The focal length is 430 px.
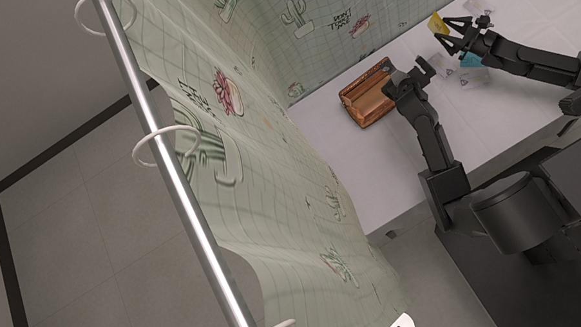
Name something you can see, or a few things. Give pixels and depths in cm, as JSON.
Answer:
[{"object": "silver card", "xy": [480, 78], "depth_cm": 126.6}]

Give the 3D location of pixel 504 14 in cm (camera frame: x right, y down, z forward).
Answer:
(67.5, -47.0, 129.2)

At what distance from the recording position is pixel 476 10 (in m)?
1.32

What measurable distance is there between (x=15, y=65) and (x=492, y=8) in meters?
2.08

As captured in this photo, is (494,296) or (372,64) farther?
(494,296)

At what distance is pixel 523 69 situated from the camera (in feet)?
3.58

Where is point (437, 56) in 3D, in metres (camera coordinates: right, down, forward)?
(0.471, -0.343, 1.328)

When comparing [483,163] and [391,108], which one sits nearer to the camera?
[483,163]

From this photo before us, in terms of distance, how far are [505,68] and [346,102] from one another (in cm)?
46.8

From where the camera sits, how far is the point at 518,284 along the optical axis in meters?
1.54

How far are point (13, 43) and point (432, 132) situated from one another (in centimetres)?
190.1

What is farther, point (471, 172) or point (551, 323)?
point (551, 323)

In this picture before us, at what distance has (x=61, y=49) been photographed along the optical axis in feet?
6.93

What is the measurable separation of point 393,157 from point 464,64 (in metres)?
0.37

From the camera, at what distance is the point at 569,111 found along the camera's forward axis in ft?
2.23

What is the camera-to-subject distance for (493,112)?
1.23 metres

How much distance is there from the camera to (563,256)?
1.11 metres

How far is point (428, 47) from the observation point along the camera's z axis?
1347mm
